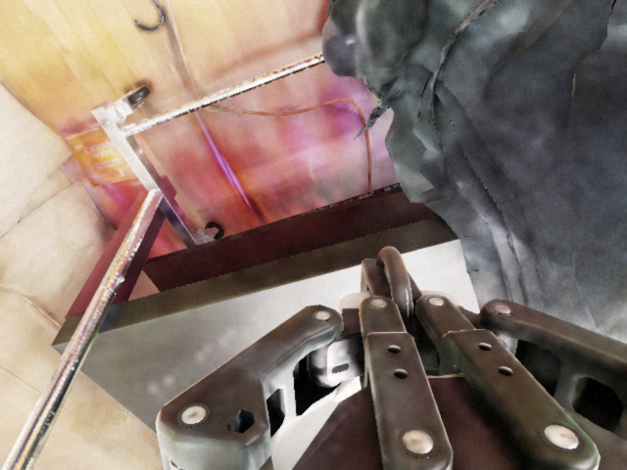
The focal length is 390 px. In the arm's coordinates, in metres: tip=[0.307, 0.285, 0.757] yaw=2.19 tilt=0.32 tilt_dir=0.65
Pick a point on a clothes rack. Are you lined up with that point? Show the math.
Clothes rack: pixel (49, 407)
Where the gripper would land: (312, 16)
Gap right in the picture: about -0.306 m
Gap up in the picture: about -0.277 m
Picture right, in the arm's axes = (cos(yaw), sin(yaw)) = (cos(2.19), sin(2.19)) = (-0.580, 0.814)
Picture up, in the arm's axes = (-sin(yaw), cos(yaw)) = (-0.814, -0.580)
Move = gap right * picture right + gap up * picture up = -0.306 * (-0.580, 0.814) + (-0.277) * (-0.814, -0.580) = (0.403, -0.088) m
Goal = tip + move = (0.307, 0.285) + (0.403, -0.088) = (0.710, 0.197) m
Distance to move = sqrt(0.403^2 + (-0.088)^2) = 0.412 m
Lined up (within 0.02 m)? 0.412 >= 0.02, so no
